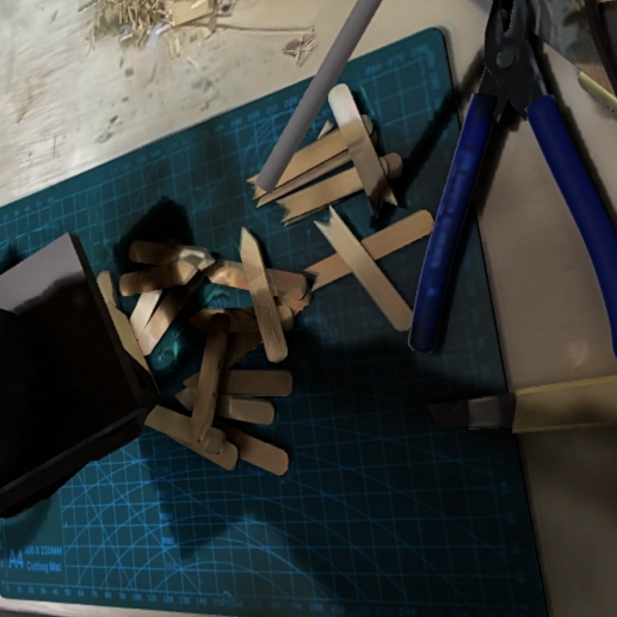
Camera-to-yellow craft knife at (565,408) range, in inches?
~8.4 inches
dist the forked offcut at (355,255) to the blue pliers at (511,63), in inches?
~3.5 inches
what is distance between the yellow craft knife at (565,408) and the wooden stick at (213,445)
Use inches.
~5.8 inches
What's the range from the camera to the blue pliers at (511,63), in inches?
~8.8 inches
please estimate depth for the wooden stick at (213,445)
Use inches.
~11.2 inches
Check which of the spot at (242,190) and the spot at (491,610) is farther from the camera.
The spot at (242,190)
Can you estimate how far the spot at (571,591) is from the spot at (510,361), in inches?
~3.1 inches
